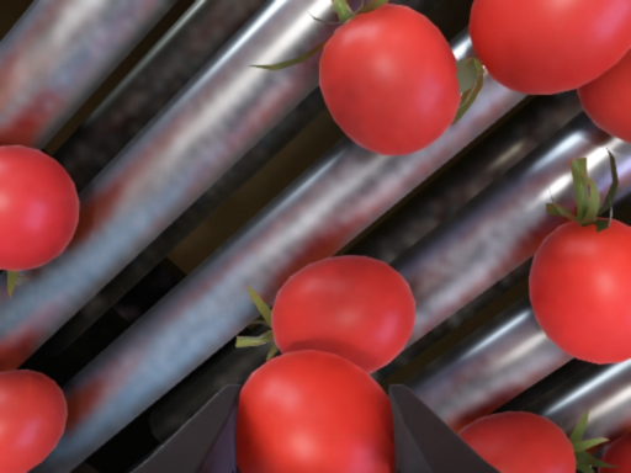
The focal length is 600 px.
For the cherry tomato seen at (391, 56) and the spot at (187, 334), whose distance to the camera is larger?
spot at (187, 334)
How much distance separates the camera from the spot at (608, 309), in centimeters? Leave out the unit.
11.7
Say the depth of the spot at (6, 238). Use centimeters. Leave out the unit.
11.4
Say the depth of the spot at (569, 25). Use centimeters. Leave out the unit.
9.2
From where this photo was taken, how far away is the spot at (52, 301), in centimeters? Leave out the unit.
14.0
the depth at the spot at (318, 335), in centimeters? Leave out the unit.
12.1
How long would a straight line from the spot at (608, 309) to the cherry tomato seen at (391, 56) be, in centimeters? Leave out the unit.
6.5
